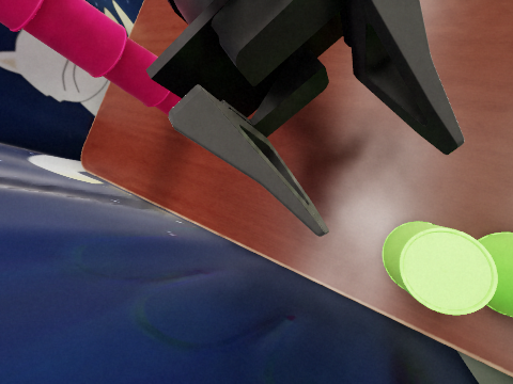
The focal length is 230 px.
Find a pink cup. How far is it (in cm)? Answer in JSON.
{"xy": [86, 44], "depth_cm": 19.9}
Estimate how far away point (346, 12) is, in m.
0.100
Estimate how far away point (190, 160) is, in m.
0.311
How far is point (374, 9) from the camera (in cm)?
7.9
